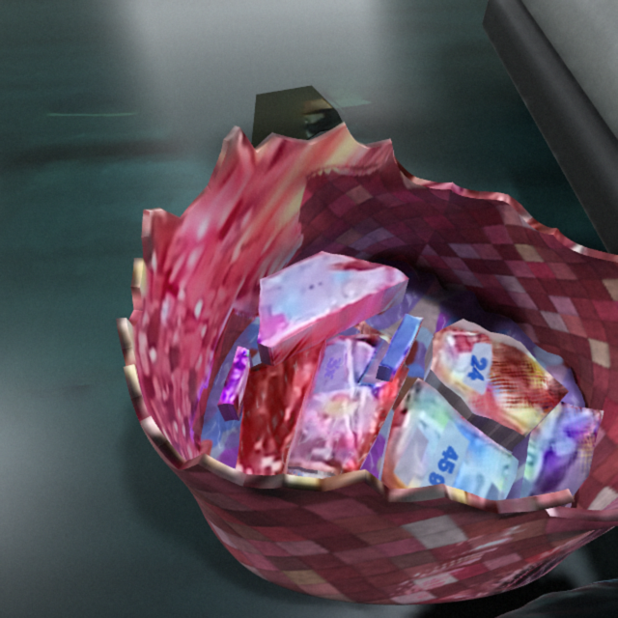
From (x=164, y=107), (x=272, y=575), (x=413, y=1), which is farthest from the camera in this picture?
(x=413, y=1)

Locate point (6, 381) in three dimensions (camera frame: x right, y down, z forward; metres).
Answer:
(-0.303, 0.073, 0.473)

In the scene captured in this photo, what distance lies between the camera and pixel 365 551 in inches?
9.06

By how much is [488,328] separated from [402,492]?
240 mm

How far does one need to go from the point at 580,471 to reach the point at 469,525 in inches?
4.57

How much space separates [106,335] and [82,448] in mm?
120

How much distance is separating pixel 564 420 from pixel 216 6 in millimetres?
933

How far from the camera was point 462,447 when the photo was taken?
1.000 ft

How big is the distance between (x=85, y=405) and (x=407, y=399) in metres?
0.317

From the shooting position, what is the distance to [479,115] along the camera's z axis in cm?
70.0

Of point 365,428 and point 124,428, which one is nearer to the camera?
point 365,428

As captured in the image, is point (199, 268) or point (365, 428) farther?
point (365, 428)

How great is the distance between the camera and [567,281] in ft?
1.045

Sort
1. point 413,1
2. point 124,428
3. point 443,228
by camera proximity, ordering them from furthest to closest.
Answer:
point 413,1
point 124,428
point 443,228

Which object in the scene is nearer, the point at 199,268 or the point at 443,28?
the point at 199,268

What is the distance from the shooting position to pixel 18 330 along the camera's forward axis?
1.658 ft

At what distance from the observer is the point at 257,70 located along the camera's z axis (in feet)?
2.529

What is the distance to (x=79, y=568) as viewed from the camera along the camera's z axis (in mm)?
383

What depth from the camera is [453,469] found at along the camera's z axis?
0.297 metres

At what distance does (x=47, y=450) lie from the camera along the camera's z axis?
435 millimetres

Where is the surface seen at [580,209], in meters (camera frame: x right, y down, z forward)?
(0.342, -0.126, 0.594)

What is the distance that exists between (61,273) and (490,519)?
51.8 centimetres

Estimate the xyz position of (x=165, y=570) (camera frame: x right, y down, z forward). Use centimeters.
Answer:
(-11.6, 21.1, 38.1)
